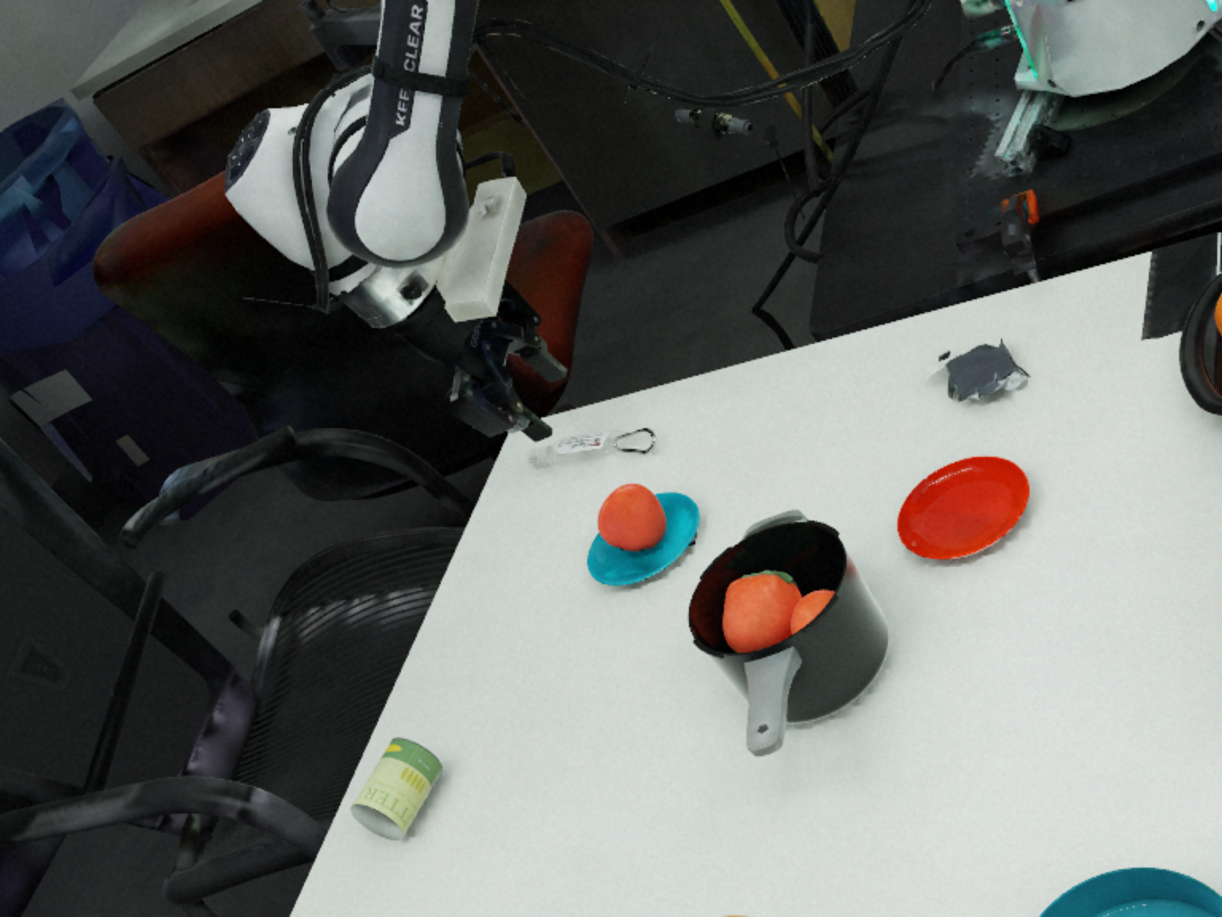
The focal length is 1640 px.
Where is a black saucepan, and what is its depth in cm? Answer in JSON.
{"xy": [815, 678], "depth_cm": 102.6}
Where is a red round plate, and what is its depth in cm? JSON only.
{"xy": [980, 507], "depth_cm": 111.7}
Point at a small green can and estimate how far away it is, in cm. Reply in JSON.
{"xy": [403, 776], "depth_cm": 118.7}
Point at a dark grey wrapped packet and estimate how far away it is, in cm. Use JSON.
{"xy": [979, 374], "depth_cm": 121.3}
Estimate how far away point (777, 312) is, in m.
2.99
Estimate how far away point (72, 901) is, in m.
2.81
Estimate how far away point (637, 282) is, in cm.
336.8
